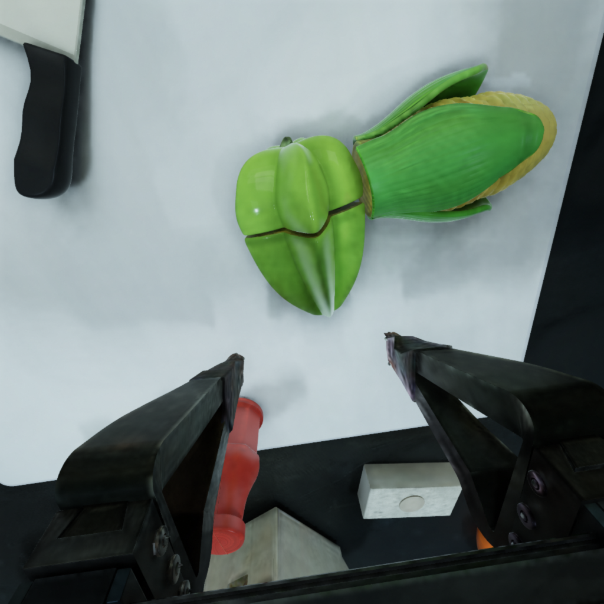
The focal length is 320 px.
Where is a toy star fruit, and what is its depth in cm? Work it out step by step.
Location: (263, 193)
Edge pixels: (236, 186), (362, 183)
Span in pixels = √((362 − 236)² + (186 − 183)²) = 126 px
Real span ≈ 4.8 cm
Distance from the camera = focal length × real span ÷ span in pixels = 320 × 4.8 ÷ 126 = 12.2 cm
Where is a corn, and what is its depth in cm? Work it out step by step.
Location: (453, 171)
Edge pixels: (442, 105), (464, 202)
Span in pixels = √((464 − 442)² + (202 − 105)²) = 99 px
Real span ≈ 3.4 cm
Distance from the camera = focal length × real span ÷ span in pixels = 320 × 3.4 ÷ 99 = 11.0 cm
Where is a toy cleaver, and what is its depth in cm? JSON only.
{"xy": [56, 39], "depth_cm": 11.3}
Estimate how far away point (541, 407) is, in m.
0.071
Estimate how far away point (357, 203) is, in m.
0.132
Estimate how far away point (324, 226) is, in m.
0.118
